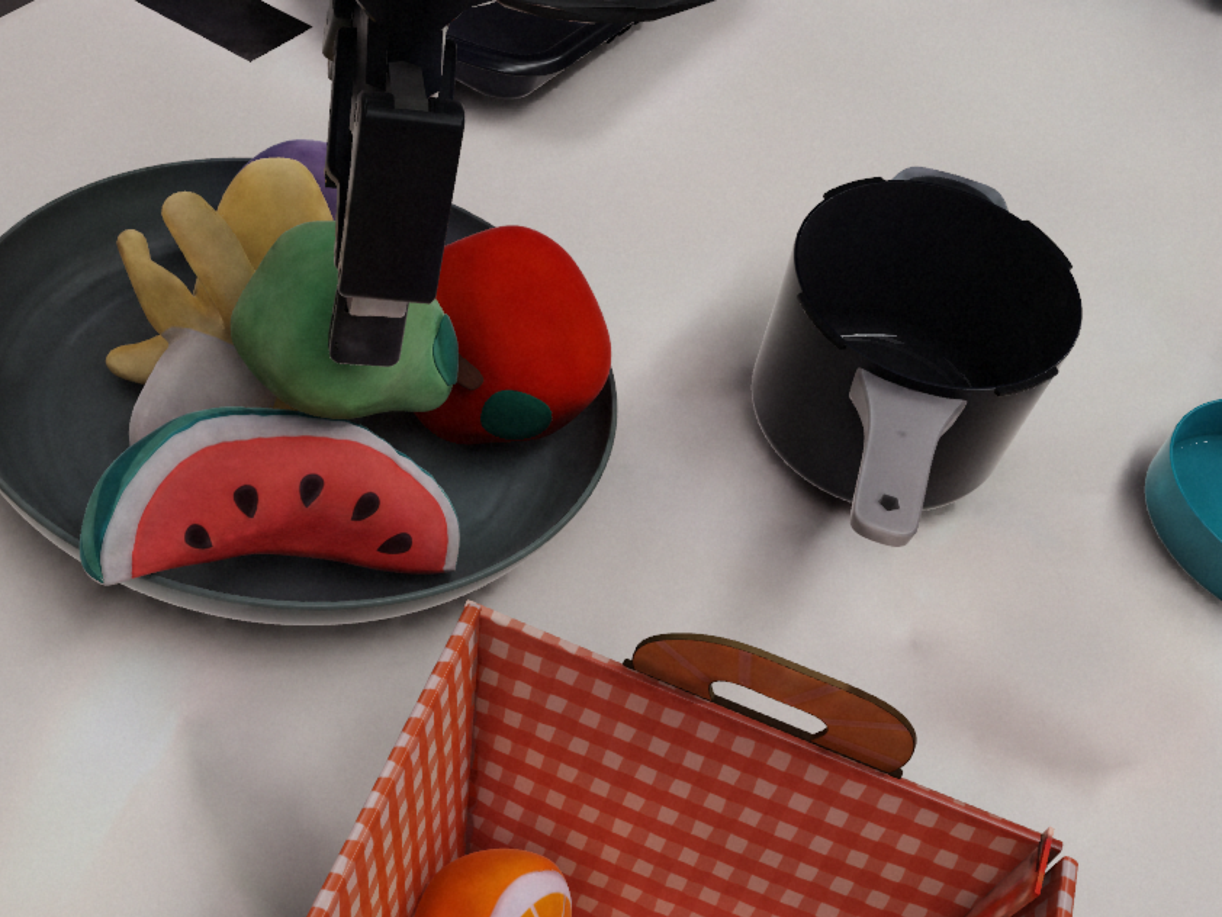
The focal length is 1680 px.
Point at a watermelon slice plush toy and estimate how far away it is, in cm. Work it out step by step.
Location: (318, 508)
Endpoints: (90, 498), (440, 486)
Size in pixels = √((440 - 90)² + (498 - 486)²) = 350 px
Physical size ≈ 12.2 cm
Distance = focal length · physical size / size in pixels = 1680 · 12.2 / 350 = 58.6 cm
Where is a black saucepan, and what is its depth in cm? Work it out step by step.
Location: (928, 288)
Endpoints: (809, 482), (998, 193)
Size in pixels = √((998 - 809)² + (482 - 193)²) = 345 px
Physical size ≈ 14.5 cm
Distance = focal length · physical size / size in pixels = 1680 · 14.5 / 345 = 70.6 cm
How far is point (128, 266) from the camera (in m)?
0.602
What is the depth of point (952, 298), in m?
0.712
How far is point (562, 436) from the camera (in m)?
0.658
